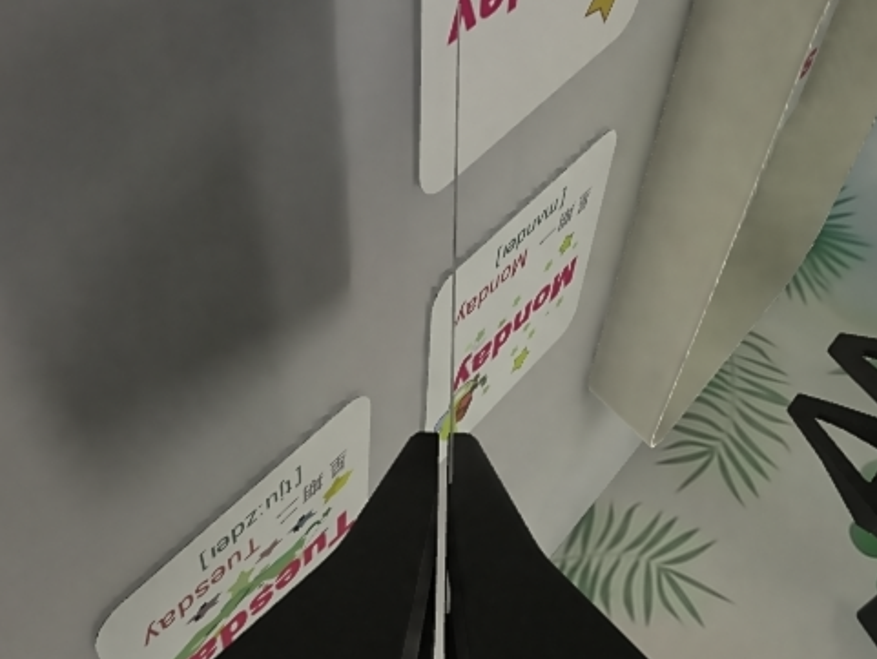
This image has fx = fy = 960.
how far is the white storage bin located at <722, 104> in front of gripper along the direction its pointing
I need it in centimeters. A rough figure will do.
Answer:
Roughly 23 centimeters.
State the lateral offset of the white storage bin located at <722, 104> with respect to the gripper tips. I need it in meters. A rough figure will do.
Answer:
Right by 0.09 meters.
